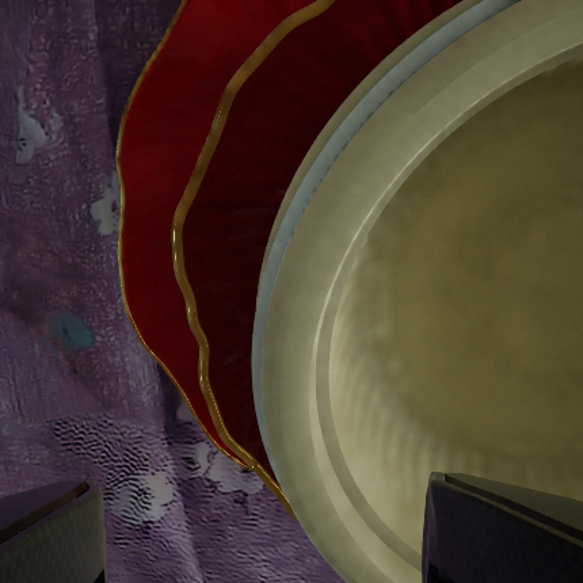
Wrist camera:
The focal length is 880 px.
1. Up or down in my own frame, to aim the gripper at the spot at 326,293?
up
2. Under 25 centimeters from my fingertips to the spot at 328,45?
yes
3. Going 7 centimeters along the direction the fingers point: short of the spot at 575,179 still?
yes
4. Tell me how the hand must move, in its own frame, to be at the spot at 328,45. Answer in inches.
0.6 inches to the right, 2.2 inches up, 4.4 inches forward
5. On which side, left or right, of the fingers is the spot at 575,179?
right
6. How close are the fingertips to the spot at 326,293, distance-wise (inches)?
2.6 inches
